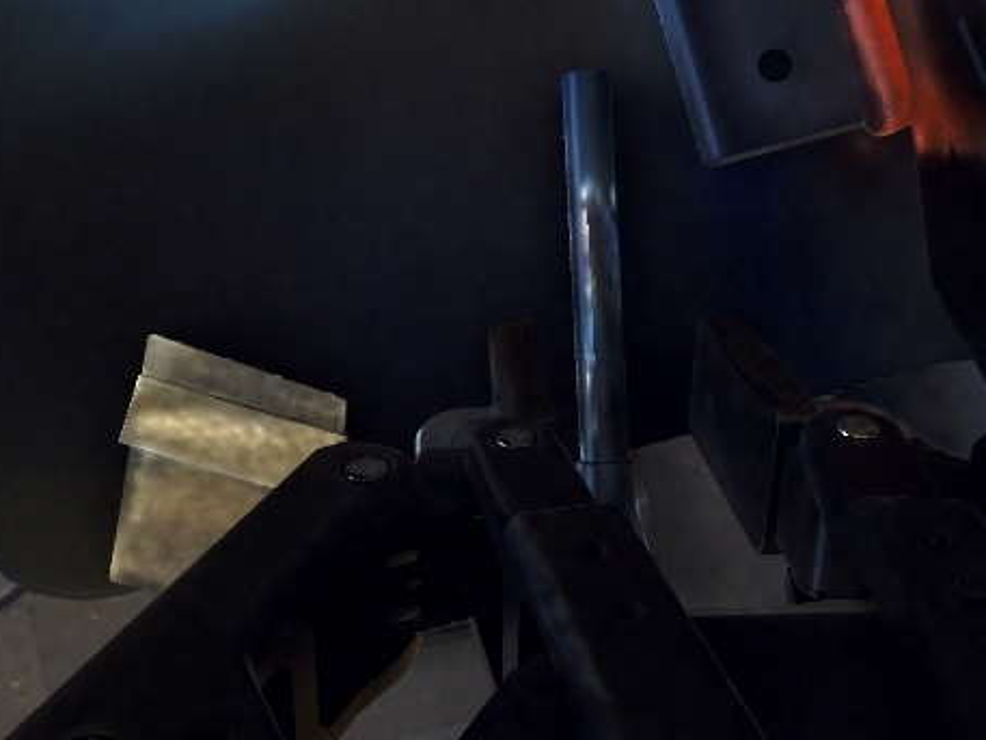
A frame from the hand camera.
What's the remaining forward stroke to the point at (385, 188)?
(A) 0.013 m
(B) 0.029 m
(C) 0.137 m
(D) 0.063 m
(B) 0.029 m
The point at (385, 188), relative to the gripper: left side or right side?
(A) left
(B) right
(A) left
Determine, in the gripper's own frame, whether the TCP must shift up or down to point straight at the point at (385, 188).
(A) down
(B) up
(B) up
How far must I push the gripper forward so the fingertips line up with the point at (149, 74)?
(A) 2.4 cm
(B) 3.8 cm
(B) 3.8 cm
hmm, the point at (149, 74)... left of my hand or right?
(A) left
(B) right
(A) left
